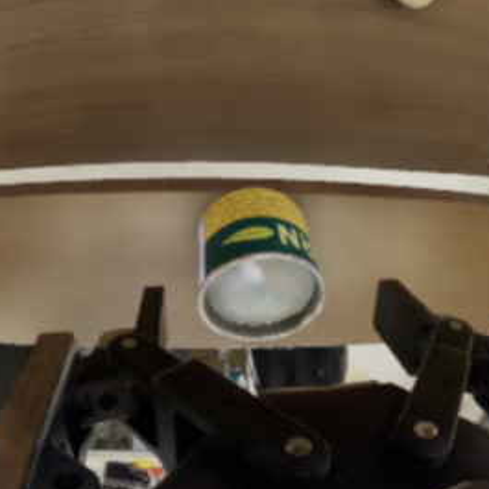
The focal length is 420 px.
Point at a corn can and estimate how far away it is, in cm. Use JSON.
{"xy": [250, 244], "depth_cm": 19.5}
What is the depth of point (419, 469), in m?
0.065
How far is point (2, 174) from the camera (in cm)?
115.6
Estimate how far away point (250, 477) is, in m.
0.070
